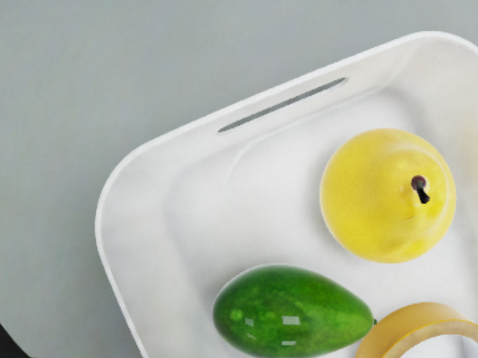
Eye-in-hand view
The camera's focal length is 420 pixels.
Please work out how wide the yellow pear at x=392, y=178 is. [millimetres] approx. 72 mm
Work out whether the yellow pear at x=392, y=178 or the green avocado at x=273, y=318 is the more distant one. the green avocado
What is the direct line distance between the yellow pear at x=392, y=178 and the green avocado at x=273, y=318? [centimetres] approx. 9.2 cm
